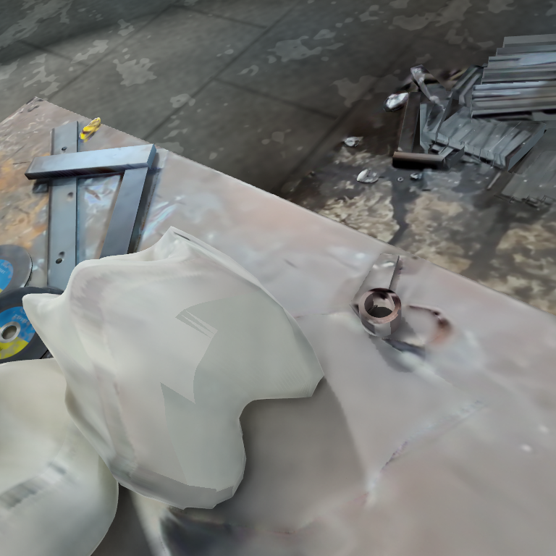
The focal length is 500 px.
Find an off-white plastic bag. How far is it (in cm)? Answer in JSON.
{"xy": [179, 316], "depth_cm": 34.1}
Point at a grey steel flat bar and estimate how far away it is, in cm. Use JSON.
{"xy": [62, 216], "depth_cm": 58.8}
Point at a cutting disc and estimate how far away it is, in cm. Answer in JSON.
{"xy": [6, 260], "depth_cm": 56.4}
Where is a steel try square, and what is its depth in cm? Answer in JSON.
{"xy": [139, 166], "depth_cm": 60.9}
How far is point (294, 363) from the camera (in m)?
0.382
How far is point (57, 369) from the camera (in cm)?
42.1
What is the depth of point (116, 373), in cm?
32.5
